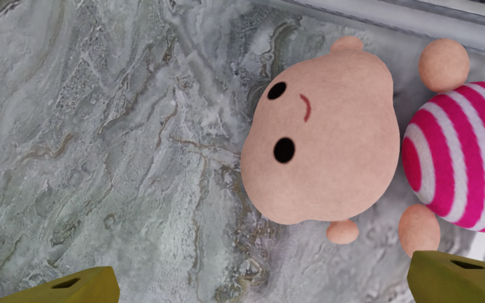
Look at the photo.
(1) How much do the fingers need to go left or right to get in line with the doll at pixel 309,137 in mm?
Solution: right: 25 millimeters
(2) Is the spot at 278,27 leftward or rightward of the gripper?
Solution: right
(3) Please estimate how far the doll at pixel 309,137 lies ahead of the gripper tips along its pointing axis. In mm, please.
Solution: approximately 53 millimeters
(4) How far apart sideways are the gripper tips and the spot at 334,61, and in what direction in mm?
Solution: right: 39 millimeters
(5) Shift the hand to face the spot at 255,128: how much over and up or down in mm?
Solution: left: 0 millimeters, up: 19 millimeters
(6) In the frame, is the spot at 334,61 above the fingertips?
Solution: yes
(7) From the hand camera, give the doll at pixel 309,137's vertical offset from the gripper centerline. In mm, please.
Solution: up: 24 millimeters
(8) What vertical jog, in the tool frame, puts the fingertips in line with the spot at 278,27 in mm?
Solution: up: 72 millimeters
